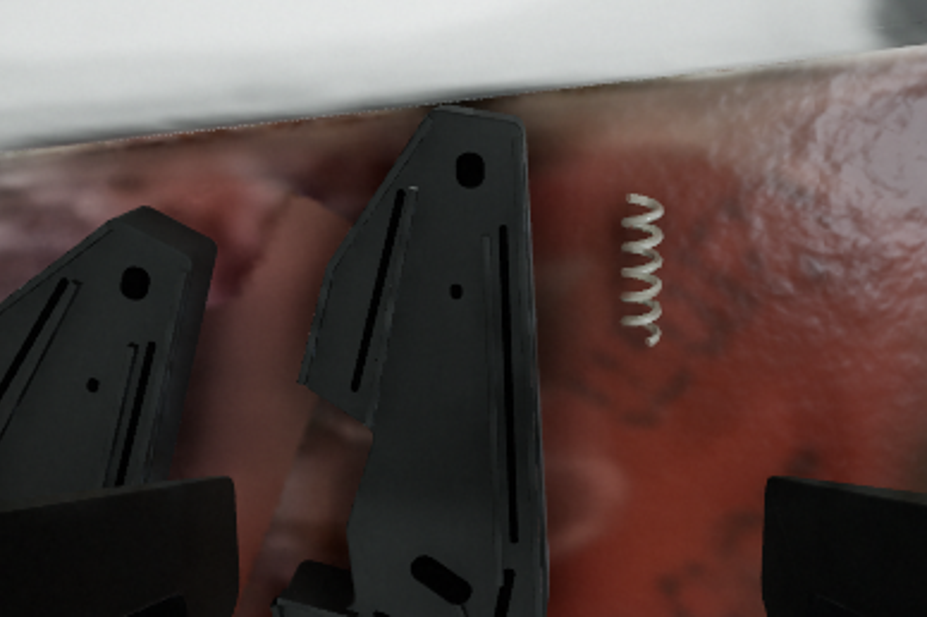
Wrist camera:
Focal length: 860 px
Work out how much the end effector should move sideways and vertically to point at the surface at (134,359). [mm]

57 left / 9 up

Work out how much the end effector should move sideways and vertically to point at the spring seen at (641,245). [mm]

21 right / 26 up

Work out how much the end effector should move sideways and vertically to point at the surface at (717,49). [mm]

29 right / 55 up

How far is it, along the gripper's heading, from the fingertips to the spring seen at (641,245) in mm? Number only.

39

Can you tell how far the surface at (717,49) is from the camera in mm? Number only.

118

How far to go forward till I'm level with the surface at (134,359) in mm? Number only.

37

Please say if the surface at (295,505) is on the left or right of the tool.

left

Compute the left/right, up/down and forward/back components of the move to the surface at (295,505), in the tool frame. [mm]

37 left / 22 down / 51 forward

